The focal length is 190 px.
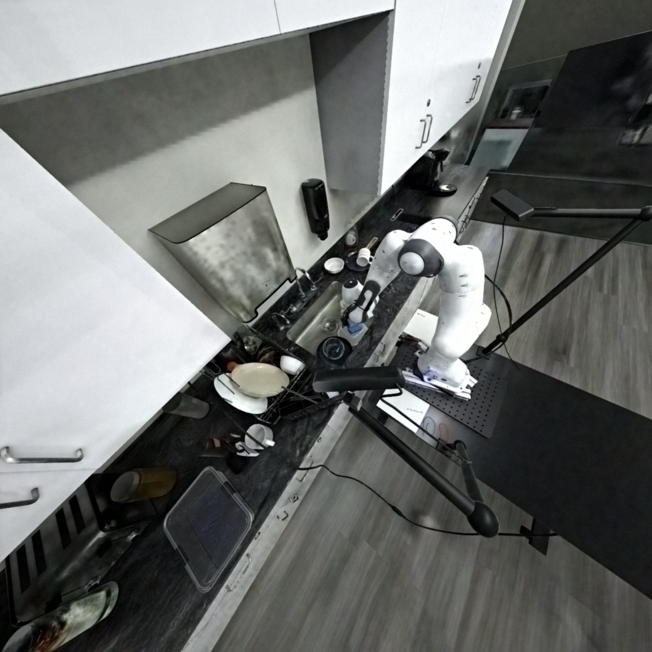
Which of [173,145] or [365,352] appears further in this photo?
[365,352]

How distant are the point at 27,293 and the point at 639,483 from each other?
1.71 meters

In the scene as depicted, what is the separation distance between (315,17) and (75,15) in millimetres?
441

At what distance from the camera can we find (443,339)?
635mm

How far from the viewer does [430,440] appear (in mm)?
857

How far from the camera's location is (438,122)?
113.7cm

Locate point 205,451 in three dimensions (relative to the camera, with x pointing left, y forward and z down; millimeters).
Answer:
(431, 693, 445)

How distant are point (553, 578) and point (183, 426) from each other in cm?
211.1

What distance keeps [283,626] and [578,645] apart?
1.47 m

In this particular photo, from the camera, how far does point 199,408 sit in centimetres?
89.7

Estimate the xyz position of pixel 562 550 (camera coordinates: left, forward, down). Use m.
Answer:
(-1.339, 1.103, 1.270)

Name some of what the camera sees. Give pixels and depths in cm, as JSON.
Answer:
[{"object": "wall cupboard door", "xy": [422, 29], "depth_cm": 68.6}, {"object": "clear plastic container", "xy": [218, 505], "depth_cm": 68.0}]

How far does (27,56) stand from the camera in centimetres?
21.1

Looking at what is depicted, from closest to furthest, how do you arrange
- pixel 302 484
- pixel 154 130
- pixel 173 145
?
pixel 154 130, pixel 173 145, pixel 302 484

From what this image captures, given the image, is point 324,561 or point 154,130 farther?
point 324,561

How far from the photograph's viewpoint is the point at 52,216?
0.26 m

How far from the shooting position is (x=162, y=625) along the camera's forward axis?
1.970ft

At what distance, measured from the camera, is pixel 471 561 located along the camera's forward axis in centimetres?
112.8
